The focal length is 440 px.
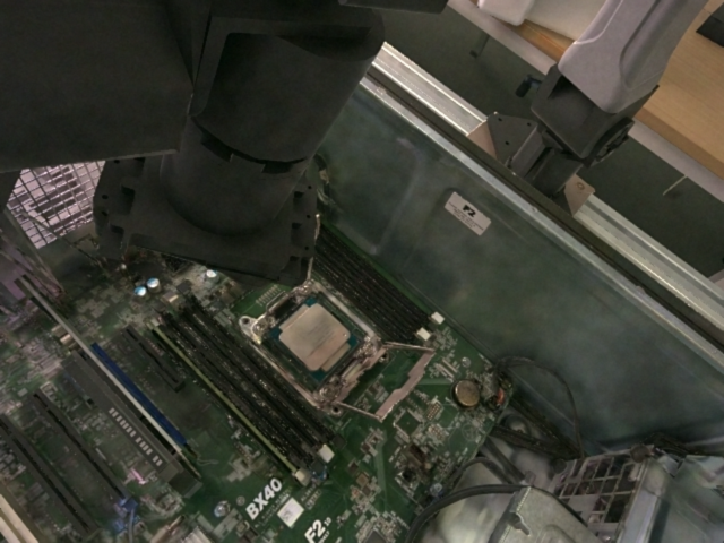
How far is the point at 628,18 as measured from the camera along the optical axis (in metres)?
0.297

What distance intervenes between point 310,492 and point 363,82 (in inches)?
10.29

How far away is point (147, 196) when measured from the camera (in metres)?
0.190

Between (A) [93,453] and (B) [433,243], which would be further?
(B) [433,243]

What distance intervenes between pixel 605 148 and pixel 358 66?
0.346 m

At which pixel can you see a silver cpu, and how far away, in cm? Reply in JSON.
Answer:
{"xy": [327, 336], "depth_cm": 33.1}

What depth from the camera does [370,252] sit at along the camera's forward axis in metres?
0.385

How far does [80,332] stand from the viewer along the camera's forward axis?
299 mm

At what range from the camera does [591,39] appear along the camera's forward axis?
0.329 m

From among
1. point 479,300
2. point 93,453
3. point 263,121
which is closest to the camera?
point 263,121

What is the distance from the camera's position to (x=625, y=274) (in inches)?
9.30

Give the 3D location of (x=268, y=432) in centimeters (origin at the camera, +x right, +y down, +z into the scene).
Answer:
(-6.3, 10.8, 29.4)

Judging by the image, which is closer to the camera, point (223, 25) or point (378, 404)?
point (223, 25)

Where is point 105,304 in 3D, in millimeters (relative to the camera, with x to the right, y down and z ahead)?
(-183, 24, 312)

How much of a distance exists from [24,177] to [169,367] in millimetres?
221

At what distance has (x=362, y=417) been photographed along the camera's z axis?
12.38 inches

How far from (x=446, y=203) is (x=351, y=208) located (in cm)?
10.2

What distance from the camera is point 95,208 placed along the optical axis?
185 millimetres
